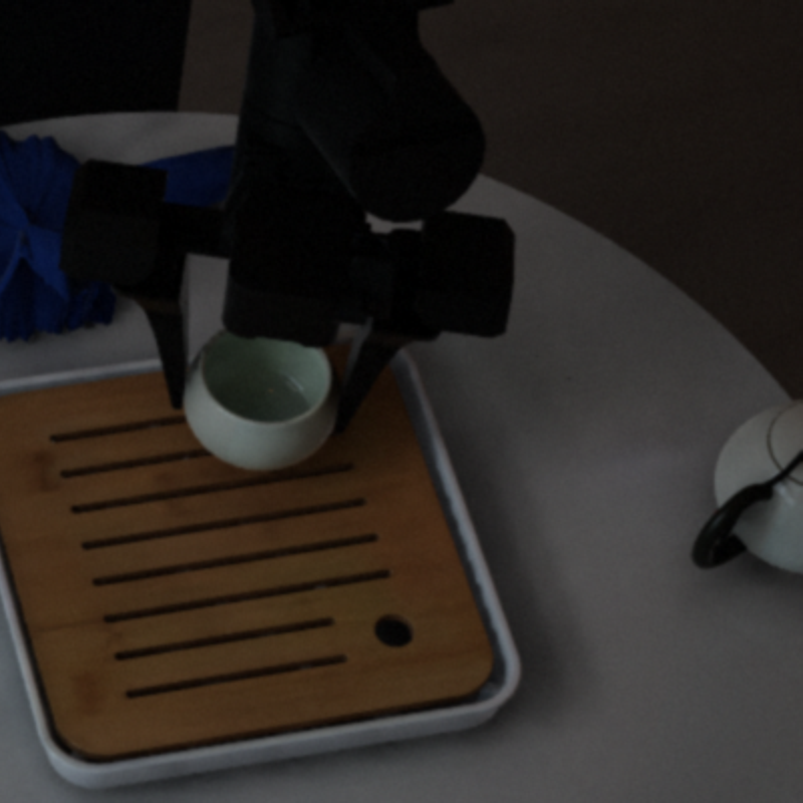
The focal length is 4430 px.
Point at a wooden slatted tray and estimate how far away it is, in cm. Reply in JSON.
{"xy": [414, 587], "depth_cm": 187.4}
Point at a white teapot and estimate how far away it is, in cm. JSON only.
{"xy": [747, 474], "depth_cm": 189.8}
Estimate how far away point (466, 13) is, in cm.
313.0
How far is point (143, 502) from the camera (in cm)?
188.9
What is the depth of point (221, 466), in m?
1.904
